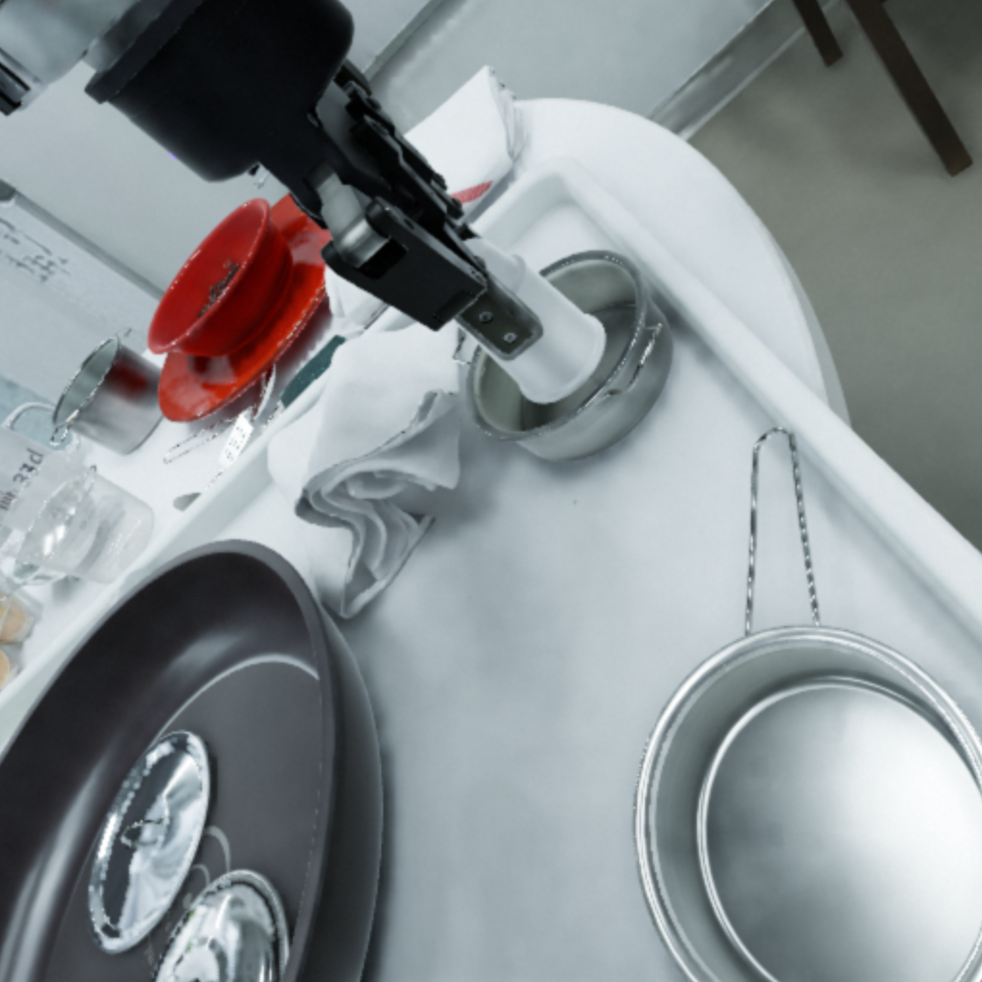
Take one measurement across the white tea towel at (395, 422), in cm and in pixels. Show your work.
Actual size ≈ 14.0 cm
Edge pixels: (305, 546), (458, 338)
Size in the image = √((458 - 305)² + (546 - 338)²) = 258 px
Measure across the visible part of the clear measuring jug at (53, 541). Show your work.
Actual size ≈ 9.5 cm
Edge pixels: (10, 504), (102, 583)
Size in the image = √((102 - 10)² + (583 - 504)²) = 121 px
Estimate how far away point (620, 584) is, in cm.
32.2
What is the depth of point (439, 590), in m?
0.389
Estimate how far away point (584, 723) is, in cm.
30.0
